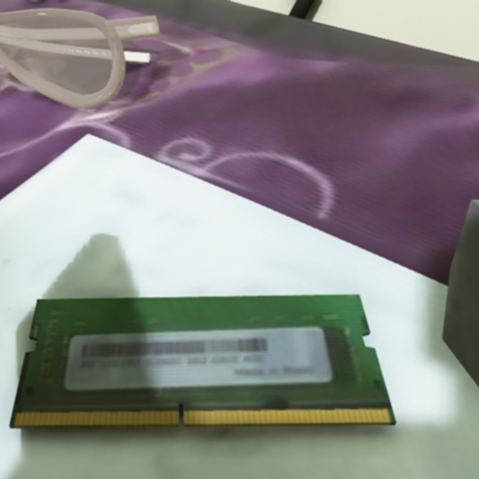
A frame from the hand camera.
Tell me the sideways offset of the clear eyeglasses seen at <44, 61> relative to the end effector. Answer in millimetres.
47 millimetres left, approximately.
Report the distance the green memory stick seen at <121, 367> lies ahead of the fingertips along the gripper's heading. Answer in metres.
Something like 0.01 metres.
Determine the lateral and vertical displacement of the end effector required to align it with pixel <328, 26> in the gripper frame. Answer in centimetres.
Move 6 centimetres right and 3 centimetres up.
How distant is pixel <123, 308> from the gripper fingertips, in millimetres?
The fingertips are 35 millimetres from pixel <123, 308>.
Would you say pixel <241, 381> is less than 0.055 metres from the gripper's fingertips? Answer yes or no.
yes
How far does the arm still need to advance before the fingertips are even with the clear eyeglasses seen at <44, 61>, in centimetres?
12 centimetres forward.
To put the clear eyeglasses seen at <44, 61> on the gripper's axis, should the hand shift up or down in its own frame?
Move up.
